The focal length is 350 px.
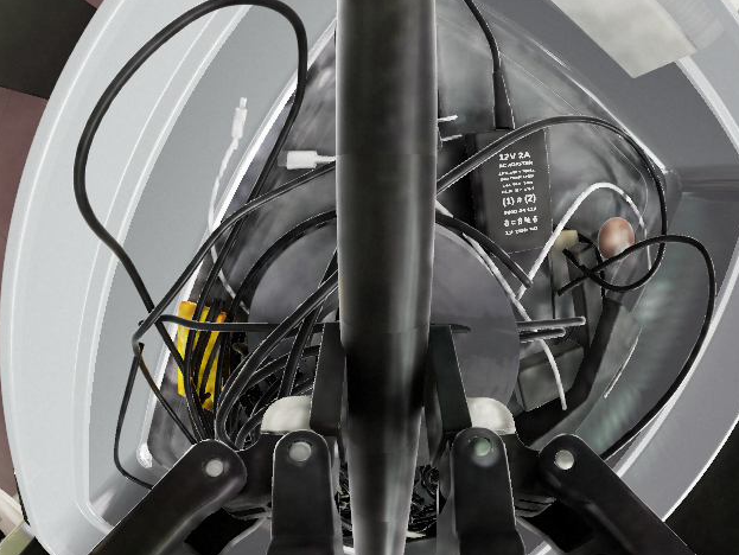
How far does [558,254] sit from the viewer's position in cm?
24.0

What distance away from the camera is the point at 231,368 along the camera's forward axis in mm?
217

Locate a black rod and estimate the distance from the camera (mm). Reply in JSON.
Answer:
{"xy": [396, 164], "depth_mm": 71}

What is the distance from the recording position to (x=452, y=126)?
225mm

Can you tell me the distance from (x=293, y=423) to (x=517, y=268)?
0.486 feet

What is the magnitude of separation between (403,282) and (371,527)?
10.1 centimetres

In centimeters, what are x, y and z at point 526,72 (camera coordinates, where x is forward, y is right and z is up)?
(21.8, 12.0, 15.8)

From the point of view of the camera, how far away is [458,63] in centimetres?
21.6

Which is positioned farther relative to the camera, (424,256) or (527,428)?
(527,428)

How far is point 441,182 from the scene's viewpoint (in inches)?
5.89

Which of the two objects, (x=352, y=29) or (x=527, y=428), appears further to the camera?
(x=527, y=428)

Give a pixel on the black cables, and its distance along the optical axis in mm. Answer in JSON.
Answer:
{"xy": [567, 397], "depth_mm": 241}

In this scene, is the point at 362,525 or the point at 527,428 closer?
the point at 362,525

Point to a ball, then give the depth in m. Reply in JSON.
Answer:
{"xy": [616, 234], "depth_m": 0.200}

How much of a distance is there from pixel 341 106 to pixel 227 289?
19.3 cm

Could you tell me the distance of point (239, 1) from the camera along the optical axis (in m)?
0.10

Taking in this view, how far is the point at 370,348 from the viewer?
0.09 metres

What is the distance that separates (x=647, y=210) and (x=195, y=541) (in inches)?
14.63

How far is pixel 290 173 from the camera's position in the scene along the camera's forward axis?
226 mm

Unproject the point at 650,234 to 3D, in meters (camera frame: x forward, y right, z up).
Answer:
(0.248, 0.260, 0.040)
